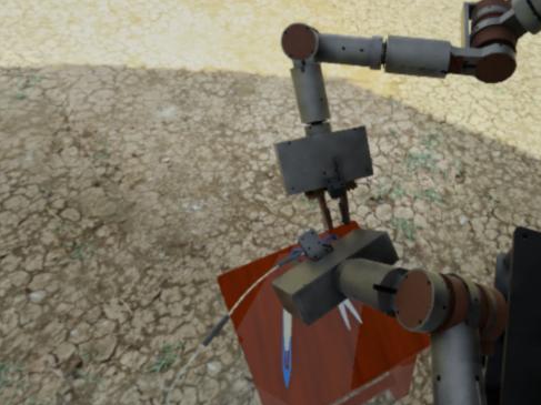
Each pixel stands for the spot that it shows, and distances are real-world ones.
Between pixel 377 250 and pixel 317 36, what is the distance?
337mm

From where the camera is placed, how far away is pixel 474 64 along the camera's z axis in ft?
1.846

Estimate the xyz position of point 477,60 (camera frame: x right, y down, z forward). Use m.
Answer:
(0.323, -0.223, 0.549)

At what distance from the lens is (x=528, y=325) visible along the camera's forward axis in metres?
0.505

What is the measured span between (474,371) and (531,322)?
29.5cm

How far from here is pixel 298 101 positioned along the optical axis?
2.012ft

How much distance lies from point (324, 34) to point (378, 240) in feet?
1.121

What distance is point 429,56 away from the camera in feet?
1.834

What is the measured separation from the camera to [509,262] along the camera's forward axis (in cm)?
64.4

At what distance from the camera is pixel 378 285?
384mm

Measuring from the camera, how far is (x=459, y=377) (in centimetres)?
30.2

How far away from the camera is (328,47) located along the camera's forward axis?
1.998 ft

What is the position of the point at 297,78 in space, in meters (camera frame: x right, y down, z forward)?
(0.050, -0.188, 0.599)

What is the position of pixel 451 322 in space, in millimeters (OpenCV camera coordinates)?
(160, 104, 319)

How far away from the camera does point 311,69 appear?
1.934 ft

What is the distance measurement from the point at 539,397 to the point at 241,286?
0.462m
